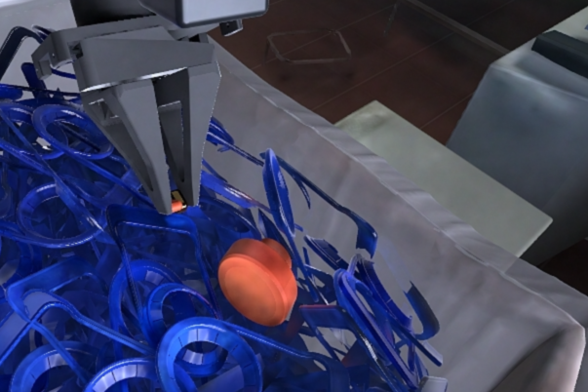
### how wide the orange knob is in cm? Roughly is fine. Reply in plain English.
5 centimetres or so.

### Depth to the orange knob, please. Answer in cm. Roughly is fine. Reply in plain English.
Looks like 35 centimetres.

